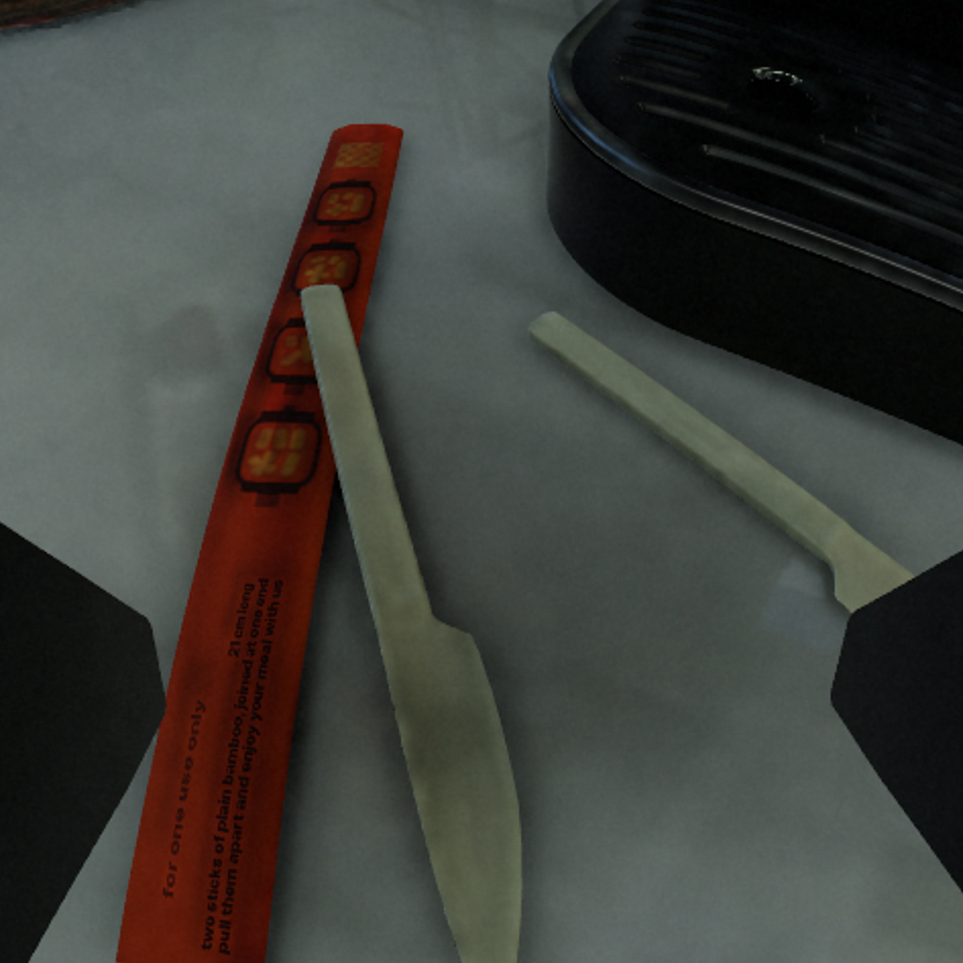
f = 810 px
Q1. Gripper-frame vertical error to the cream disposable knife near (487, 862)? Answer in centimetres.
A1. down by 4.8

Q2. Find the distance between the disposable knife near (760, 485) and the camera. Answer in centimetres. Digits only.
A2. 15.1

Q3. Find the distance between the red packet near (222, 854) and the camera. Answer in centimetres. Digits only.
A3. 10.9

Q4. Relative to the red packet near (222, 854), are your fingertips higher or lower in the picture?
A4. higher

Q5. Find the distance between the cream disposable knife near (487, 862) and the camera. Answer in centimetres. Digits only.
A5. 11.1

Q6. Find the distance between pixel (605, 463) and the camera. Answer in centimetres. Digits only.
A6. 16.0

